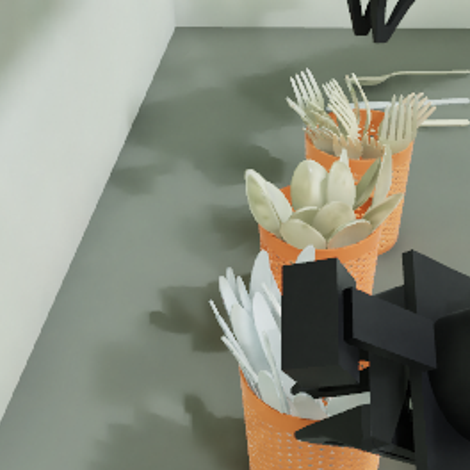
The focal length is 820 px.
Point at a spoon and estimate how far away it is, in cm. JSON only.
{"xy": [383, 189], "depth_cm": 59.8}
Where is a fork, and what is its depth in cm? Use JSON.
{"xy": [319, 97], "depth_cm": 71.0}
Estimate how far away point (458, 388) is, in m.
0.329
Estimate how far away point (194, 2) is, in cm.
119.5
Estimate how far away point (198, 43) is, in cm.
116.6
